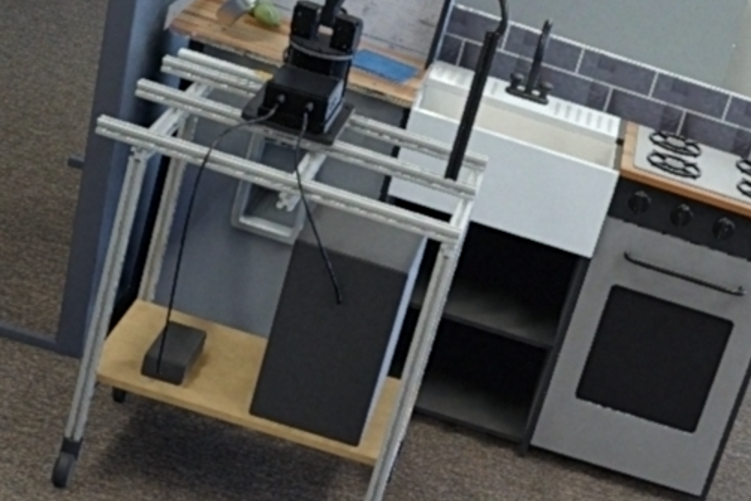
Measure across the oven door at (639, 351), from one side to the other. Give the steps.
Real size: about 29.2 cm
Opposite edges: (568, 328), (740, 385)
Apparent size = sqrt((740 - 568)^2 + (385 - 328)^2) = 181 px
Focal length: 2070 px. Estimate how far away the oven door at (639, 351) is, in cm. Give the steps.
Depth = focal length * real size / apparent size = 2070 * 29.2 / 181 = 333.9 cm
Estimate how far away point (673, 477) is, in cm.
340.7
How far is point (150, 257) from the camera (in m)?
3.064
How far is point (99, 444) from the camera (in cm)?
301.0
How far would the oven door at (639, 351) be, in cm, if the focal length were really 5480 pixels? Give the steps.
Depth = focal length * real size / apparent size = 5480 * 29.2 / 181 = 884.1 cm
